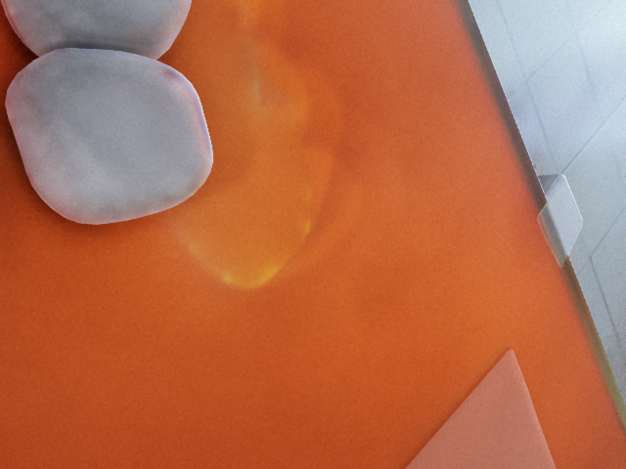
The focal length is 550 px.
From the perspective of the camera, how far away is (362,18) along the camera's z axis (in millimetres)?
378

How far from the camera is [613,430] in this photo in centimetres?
60.4

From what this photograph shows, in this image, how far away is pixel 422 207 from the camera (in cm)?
41.7

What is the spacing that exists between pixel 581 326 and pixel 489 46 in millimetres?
1485

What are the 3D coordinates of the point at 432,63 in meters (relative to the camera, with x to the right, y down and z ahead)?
(0.092, -0.132, 0.420)

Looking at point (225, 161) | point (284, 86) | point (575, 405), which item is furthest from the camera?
point (575, 405)

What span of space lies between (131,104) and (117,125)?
1.1 centimetres

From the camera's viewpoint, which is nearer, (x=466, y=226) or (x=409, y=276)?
(x=409, y=276)

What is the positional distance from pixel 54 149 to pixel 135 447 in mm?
165

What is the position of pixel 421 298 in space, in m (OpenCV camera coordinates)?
(0.083, 0.049, 0.420)

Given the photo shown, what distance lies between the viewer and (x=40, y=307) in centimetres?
26.5

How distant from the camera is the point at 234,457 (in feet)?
1.082

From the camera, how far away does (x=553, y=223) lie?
1.710 feet

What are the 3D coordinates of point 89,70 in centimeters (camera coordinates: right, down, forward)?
(-9.3, -6.8, 22.6)

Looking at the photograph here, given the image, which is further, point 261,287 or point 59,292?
point 261,287

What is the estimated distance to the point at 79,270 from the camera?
27.5 centimetres

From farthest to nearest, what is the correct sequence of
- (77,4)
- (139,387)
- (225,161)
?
(225,161) → (139,387) → (77,4)

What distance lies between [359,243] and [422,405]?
14.4 centimetres

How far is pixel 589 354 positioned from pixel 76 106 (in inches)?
21.52

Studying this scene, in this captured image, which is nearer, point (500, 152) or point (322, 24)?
point (322, 24)

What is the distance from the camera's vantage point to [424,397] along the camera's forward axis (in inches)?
16.76

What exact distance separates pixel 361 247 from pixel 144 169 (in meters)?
0.182

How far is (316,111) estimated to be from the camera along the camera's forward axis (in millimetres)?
357
